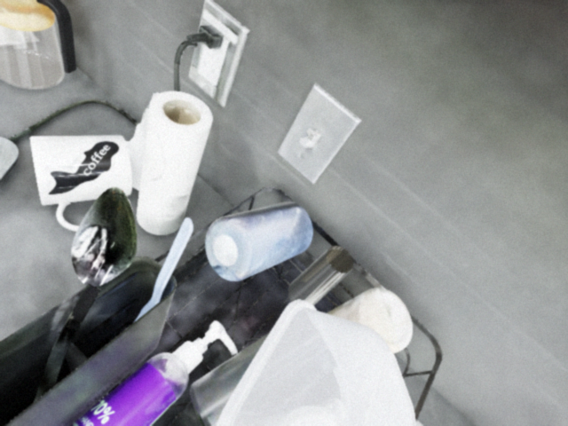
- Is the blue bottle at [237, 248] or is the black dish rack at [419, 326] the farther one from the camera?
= black dish rack
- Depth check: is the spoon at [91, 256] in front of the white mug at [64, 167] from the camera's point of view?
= yes
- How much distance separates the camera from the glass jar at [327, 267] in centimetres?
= 40.8
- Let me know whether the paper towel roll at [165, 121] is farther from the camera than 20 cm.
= yes
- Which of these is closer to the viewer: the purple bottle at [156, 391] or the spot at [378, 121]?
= purple bottle at [156, 391]
